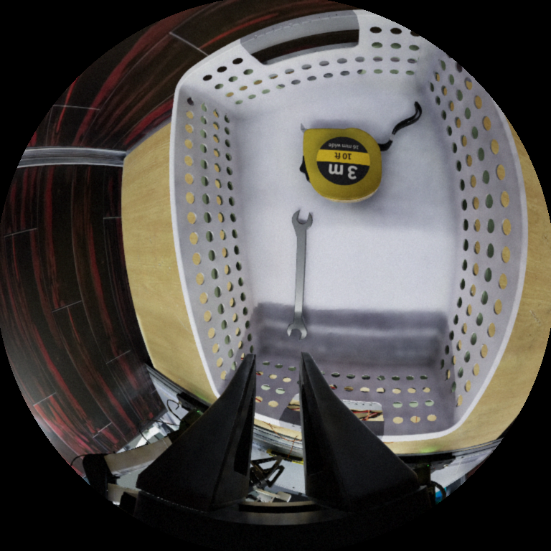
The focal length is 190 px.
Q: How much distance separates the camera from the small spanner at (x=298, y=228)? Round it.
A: The small spanner at (x=298, y=228) sits about 0.16 metres away.
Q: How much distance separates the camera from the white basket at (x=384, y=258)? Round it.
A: The white basket at (x=384, y=258) sits about 0.14 metres away.
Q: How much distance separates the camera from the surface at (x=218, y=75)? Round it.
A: The surface at (x=218, y=75) sits about 0.09 metres away.
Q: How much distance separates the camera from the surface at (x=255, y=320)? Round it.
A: The surface at (x=255, y=320) sits about 0.20 metres away.
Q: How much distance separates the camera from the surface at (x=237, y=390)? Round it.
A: The surface at (x=237, y=390) sits about 0.06 metres away.
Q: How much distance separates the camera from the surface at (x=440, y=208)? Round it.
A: The surface at (x=440, y=208) sits about 0.11 metres away.
